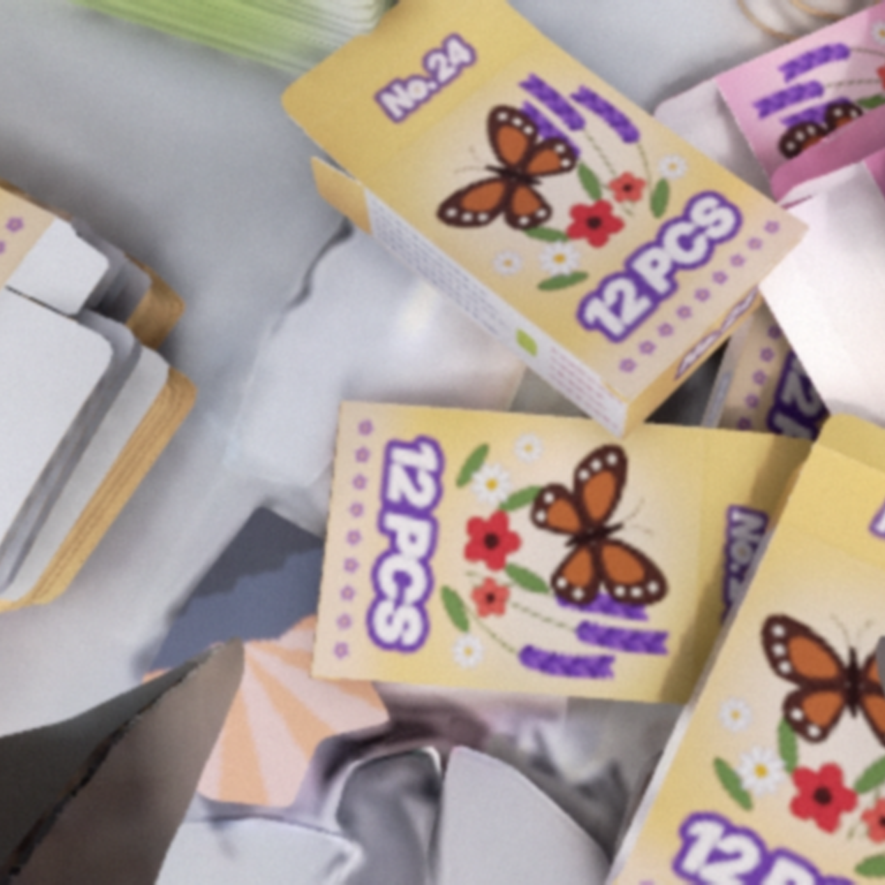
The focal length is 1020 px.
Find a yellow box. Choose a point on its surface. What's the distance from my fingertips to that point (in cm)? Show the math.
Where the fingertips would meet: pixel (561, 644), depth ≈ 12.8 cm
Yellow box: pixel (570, 263), depth ≈ 24.2 cm
Ahead = object depth - fingertip depth = 24.2 - 12.8 = 11.4 cm
Right of the fingertips ≈ 0.1 cm
Down from the fingertips ≈ -6.7 cm
Total distance = sqrt(ahead^2 + right^2 + down^2) = sqrt(11.4^2 + 0.1^2 + (-6.7)^2) = 13.2 cm
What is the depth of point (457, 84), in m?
0.262
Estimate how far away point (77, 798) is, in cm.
8.3
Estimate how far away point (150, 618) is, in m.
0.253
